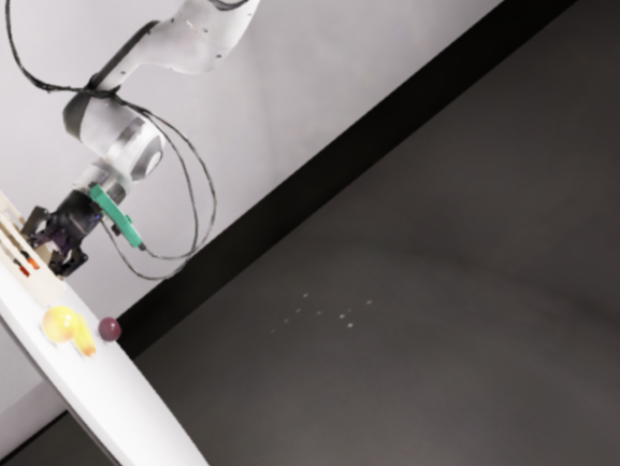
depth reading for the point at column 260, row 75 ... 2.8 m
spatial distance the point at column 37, row 448 to the point at column 532, row 392 ... 1.4 m
estimated depth of the point at column 420, row 306 ... 2.6 m
the point at column 169, row 22 distance from viewpoint ... 1.7 m
farther object (the point at column 444, row 251 | the point at column 532, row 392) ... the point at column 444, row 251
depth at the point at column 37, row 448 ... 2.9 m
distance the point at column 169, row 22 to the point at column 137, row 99 ... 0.9 m
depth at the point at column 137, row 99 ... 2.6 m
